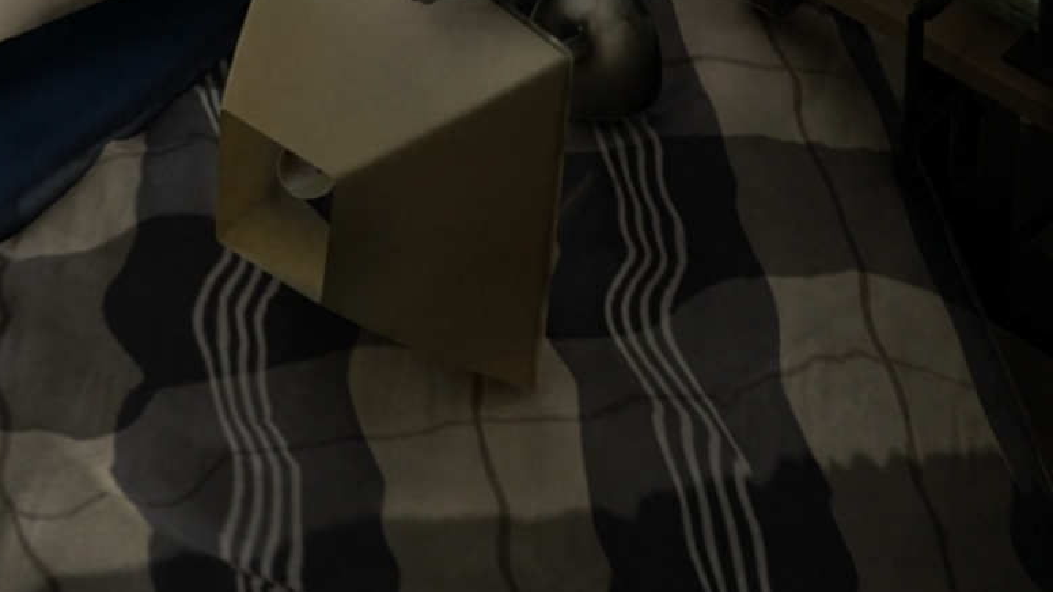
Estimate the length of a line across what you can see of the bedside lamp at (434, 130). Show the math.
Real size ≈ 24.8 cm
Edge pixels: (236, 49), (561, 183)
Apparent size = √((561 - 236)² + (183 - 49)²) = 352 px
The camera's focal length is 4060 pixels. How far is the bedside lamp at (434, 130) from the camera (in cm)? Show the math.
Depth = focal length × real size / apparent size = 4060 × 24.8 / 352 = 286.0 cm
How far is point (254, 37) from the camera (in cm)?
287.4
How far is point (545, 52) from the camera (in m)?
2.80
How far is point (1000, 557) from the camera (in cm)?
290.8
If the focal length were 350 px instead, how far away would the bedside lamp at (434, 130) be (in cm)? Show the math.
Depth = focal length × real size / apparent size = 350 × 24.8 / 352 = 24.7 cm
